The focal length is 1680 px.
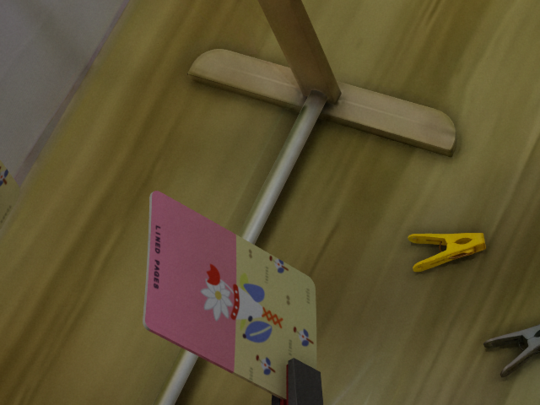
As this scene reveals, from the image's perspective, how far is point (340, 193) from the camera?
49.56 inches

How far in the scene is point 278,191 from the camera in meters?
1.24

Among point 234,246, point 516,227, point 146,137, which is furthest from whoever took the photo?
point 146,137

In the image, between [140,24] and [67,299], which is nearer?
[67,299]

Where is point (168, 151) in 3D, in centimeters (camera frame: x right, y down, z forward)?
(-7.9, -4.0, 130.6)

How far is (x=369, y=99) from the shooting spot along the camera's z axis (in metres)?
1.28

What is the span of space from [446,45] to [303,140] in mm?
143

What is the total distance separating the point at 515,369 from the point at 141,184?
0.33 m

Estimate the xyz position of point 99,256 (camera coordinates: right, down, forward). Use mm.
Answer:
(-130, 41, 1272)

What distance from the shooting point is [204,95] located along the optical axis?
4.348 feet

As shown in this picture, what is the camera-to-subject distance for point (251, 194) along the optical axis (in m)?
1.27

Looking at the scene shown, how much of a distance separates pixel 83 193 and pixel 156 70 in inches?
4.75

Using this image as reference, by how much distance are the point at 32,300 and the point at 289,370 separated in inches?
13.39

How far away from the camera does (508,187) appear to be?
1234 millimetres

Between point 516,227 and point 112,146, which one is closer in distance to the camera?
point 516,227

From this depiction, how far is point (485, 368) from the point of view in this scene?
3.837ft

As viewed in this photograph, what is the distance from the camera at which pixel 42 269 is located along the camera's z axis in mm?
1276

